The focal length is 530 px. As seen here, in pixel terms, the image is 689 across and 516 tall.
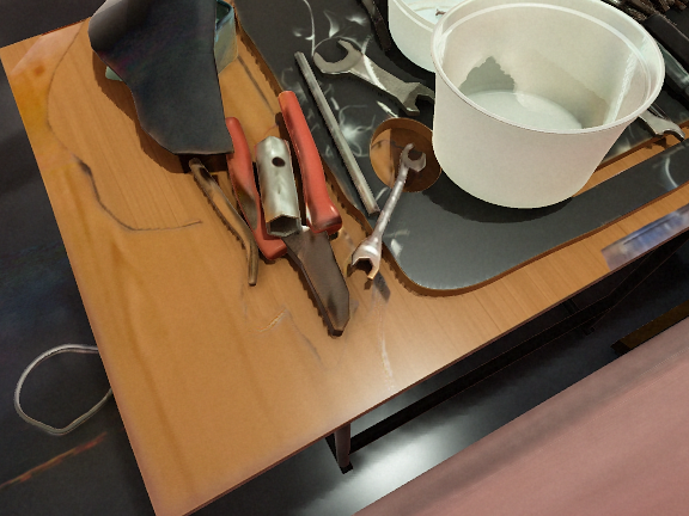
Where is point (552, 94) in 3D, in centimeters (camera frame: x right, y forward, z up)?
(18.0, 46.4, 14.2)

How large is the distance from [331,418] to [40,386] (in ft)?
3.18

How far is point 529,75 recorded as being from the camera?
462 millimetres

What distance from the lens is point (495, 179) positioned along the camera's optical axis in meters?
0.39

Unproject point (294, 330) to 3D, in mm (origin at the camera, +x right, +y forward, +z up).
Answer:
(-37, 392, -54)

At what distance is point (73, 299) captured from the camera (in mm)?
1168

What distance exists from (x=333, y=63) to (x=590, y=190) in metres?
0.25

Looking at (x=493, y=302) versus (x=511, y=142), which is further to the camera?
(x=493, y=302)

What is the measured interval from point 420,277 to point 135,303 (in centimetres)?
21.7

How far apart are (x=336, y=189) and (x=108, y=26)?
0.821ft

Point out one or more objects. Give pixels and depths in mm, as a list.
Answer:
- black mat (428, 251): 408 mm
- dark curved sheet (180, 71): 433 mm
- silver wrench (357, 59): 482 mm
- grey box spanner (284, 207): 387 mm
- red-handled pliers (304, 243): 401 mm
- white bucket (519, 135): 344 mm

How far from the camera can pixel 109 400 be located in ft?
3.53

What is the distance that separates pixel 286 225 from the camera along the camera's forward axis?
0.41 meters

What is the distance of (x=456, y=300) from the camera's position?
406mm

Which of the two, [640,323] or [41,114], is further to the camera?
[640,323]

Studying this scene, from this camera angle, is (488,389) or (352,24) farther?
(488,389)

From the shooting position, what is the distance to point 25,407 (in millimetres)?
1064

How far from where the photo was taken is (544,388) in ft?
3.67
